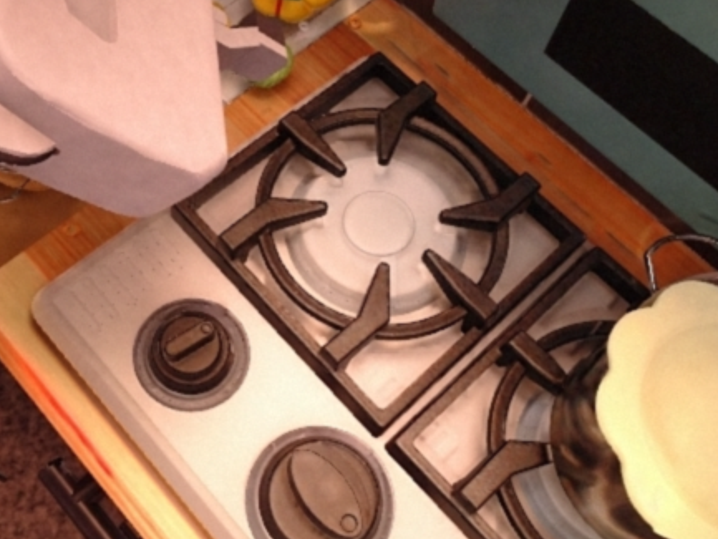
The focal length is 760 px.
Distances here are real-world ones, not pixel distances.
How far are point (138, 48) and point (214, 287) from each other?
153 mm

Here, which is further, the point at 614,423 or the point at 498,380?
the point at 498,380

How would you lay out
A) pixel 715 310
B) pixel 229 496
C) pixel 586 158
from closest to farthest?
pixel 715 310 → pixel 229 496 → pixel 586 158

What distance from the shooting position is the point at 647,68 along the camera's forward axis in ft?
0.949

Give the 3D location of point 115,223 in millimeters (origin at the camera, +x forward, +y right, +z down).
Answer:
(350, -116, -22)

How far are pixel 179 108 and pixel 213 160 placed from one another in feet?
0.053

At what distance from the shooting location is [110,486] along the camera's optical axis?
0.304m

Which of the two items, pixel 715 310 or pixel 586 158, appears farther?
pixel 586 158

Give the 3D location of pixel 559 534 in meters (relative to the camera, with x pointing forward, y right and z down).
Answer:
(0.313, 0.078, 0.105)

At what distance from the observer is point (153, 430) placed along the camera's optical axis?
0.996 ft

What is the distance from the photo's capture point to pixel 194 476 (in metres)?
0.299

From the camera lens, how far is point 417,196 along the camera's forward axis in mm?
359

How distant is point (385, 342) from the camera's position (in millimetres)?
335

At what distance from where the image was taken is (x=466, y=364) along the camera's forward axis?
33.7cm

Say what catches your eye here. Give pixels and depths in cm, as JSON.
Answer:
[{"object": "knob", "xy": [324, 478], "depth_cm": 28.7}, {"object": "pale yellow scalloped plate", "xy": [705, 448], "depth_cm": 25.5}]

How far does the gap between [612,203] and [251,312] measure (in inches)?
7.50

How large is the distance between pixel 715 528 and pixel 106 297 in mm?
239

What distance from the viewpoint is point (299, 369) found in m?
0.324
